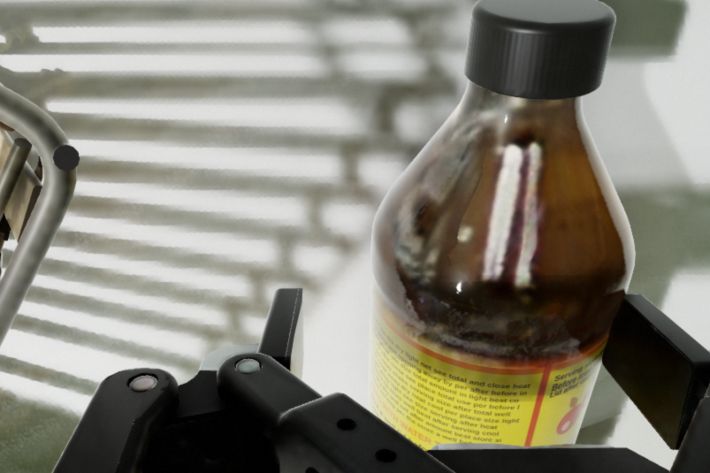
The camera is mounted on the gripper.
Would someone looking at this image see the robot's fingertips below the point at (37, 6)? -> yes
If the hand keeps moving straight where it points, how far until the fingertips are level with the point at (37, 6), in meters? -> 0.016 meters
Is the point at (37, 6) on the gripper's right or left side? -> left
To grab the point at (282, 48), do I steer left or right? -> left
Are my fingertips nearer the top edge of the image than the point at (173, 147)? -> no
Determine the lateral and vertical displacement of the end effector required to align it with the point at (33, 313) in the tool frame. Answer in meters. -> left by 0.142 meters / down by 0.024 meters
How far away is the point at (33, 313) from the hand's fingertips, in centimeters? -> 14.9 centimeters
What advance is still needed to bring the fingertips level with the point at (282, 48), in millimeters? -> 23 millimeters
